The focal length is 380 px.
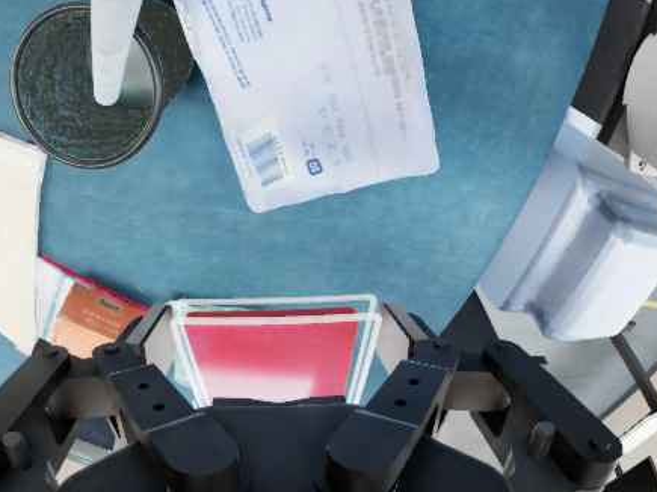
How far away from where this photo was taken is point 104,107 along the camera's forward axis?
0.225 m

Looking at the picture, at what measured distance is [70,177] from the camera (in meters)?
0.274

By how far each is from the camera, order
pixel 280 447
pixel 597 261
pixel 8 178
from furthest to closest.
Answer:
pixel 597 261 → pixel 8 178 → pixel 280 447

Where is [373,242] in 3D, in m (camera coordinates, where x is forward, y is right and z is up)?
(0.355, 0.042, 0.003)

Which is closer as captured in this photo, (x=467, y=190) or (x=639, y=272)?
(x=467, y=190)

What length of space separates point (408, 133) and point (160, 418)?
6.30 inches

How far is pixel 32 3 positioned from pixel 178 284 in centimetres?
29.1

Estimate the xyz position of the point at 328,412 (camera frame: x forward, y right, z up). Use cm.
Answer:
(7.9, 0.1, -3.7)

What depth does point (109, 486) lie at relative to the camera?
0.162ft

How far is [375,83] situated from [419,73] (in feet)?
0.072

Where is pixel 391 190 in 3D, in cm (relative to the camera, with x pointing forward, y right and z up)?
(32.2, 5.4, 4.6)

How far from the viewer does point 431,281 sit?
1.308ft

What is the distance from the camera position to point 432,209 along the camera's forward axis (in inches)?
13.36

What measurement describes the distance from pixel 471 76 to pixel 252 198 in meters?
0.196

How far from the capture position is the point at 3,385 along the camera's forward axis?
0.217 feet

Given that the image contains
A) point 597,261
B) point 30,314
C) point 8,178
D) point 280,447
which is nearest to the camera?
point 280,447

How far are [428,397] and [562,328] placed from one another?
0.501m

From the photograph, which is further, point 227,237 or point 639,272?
point 639,272

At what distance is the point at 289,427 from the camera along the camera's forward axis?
0.074 meters

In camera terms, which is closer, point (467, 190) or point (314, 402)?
point (314, 402)

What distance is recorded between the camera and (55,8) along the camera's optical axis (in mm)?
120

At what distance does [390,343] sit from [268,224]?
0.707ft

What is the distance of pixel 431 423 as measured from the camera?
8.6cm
